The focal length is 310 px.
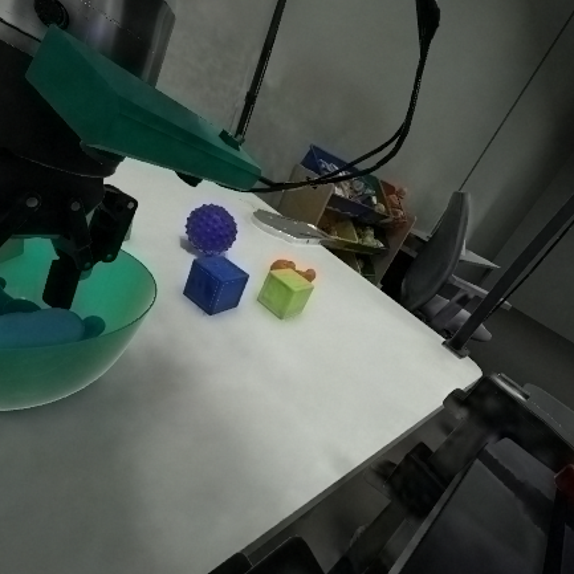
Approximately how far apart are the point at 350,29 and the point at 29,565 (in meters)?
1.90

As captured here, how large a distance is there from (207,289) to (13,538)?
0.26 meters

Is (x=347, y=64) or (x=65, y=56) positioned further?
(x=347, y=64)

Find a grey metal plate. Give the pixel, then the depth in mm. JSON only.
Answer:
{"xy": [277, 224], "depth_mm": 846}

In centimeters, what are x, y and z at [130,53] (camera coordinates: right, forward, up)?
(-7.7, 16.3, 11.9)

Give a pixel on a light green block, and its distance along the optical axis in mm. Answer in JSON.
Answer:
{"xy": [277, 288], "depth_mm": 447}

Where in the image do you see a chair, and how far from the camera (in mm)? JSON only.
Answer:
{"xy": [451, 229], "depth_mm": 1371}

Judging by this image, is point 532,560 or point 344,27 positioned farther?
point 344,27

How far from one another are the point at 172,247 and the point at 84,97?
0.42m

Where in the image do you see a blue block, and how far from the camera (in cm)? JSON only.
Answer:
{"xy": [224, 292], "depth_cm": 39.1}

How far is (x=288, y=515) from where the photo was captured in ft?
0.73

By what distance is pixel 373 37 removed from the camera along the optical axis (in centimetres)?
150.6

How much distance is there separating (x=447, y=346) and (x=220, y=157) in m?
0.60

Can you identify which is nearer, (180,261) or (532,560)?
(532,560)

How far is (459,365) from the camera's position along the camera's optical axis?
56.0 centimetres

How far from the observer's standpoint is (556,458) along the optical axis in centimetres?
15.2

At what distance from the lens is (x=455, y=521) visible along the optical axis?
138 mm

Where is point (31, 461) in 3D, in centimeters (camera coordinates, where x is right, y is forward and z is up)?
(-15.2, 19.8, -10.7)

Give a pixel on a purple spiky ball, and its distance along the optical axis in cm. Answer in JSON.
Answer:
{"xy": [222, 229], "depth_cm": 50.9}

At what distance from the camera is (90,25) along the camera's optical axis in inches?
5.79

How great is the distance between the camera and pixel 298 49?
134.5cm

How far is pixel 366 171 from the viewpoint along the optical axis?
24.7 cm
